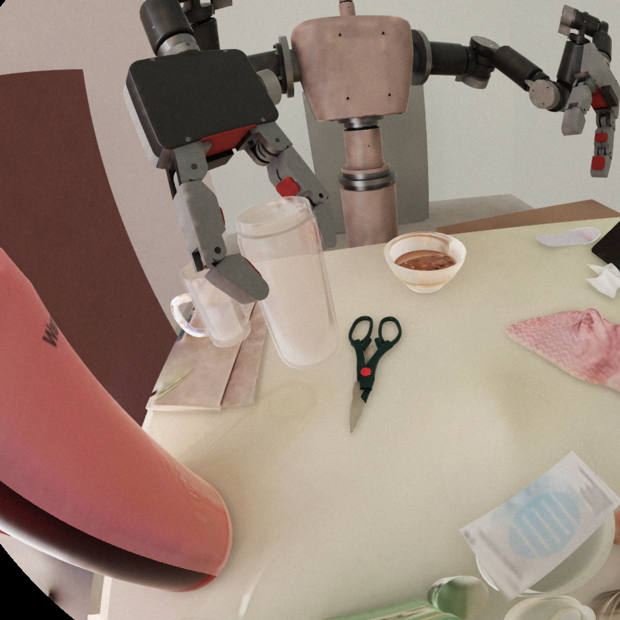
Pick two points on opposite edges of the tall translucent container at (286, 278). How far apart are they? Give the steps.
Physical size ≈ 18.7 cm
Edge pixels: (270, 199), (305, 369)
Size in pixels = sqrt((305 - 270)^2 + (369 - 199)^2) = 174 px
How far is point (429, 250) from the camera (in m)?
0.594
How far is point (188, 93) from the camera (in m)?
0.224
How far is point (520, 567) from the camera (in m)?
0.122
